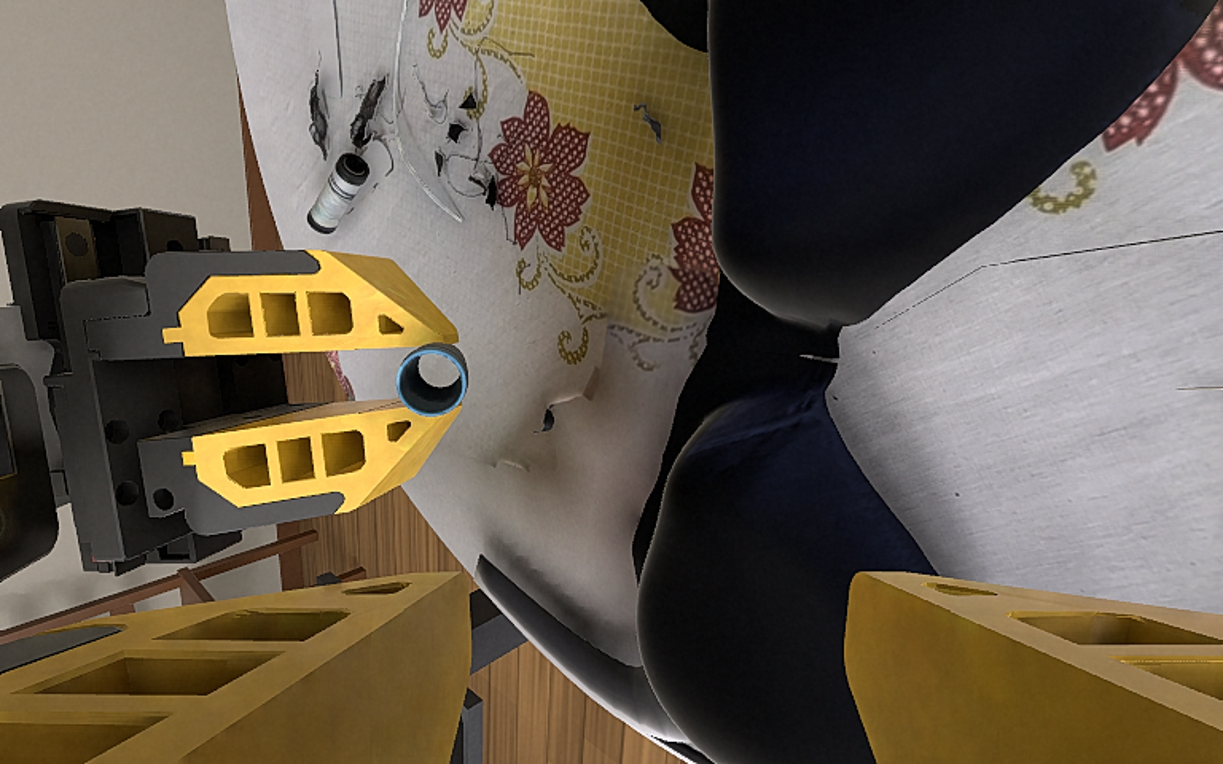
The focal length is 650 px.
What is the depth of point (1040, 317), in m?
0.179
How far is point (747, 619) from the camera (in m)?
0.176
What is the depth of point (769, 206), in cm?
14.5
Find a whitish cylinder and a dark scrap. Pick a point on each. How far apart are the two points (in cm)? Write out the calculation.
Whitish cylinder: at (322, 222), depth ≈ 41.8 cm
Dark scrap: at (359, 134), depth ≈ 38.8 cm
Difference across the image ≈ 5.7 cm
Depth difference = 41.8 − 38.8 = 3.0 cm
Distance = √(difference across the image² + depth difference²) = √(5.7² + 3.0²) = 6.4 cm
